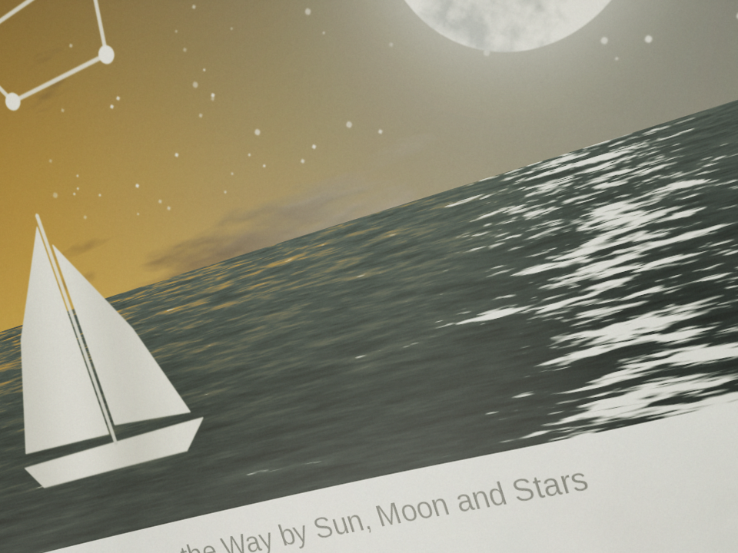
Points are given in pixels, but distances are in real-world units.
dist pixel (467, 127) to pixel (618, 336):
3.7 cm
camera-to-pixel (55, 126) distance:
19.5 cm
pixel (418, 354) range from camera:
17.8 cm
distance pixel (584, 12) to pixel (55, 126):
9.0 cm
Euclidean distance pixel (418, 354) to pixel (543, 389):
2.0 cm
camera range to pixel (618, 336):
16.6 cm
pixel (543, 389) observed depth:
17.1 cm
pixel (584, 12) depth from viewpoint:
15.9 cm
